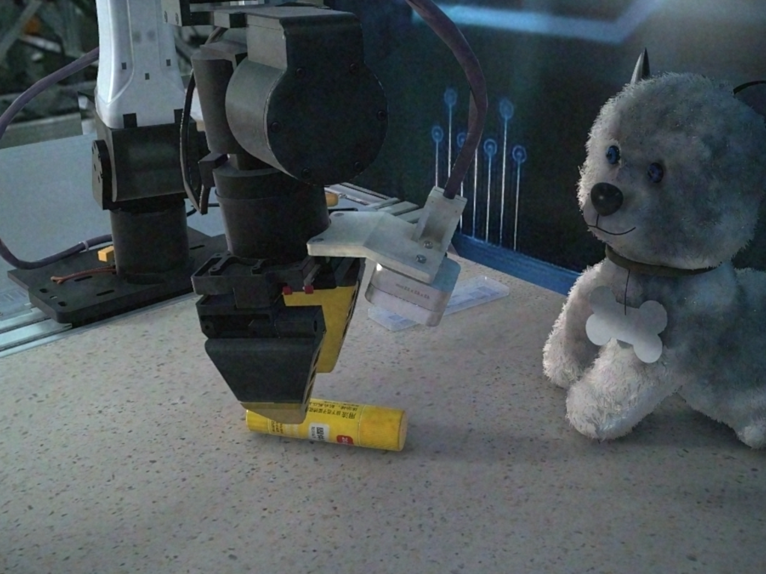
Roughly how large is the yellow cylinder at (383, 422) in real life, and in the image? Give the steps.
True size ≈ 2.5 cm
Opposite edges: (380, 448), (385, 407)
Size in the image = sqrt((385 - 380)^2 + (448 - 407)^2) = 41 px
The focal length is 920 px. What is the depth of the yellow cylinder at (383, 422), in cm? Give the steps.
Depth = focal length * true size / size in the image = 920 * 2.5 / 41 = 56.1 cm
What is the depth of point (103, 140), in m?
0.709
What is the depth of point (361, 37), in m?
0.386
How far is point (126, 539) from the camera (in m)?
0.482
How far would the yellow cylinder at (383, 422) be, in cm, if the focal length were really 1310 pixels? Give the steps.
Depth = focal length * true size / size in the image = 1310 * 2.5 / 41 = 79.9 cm
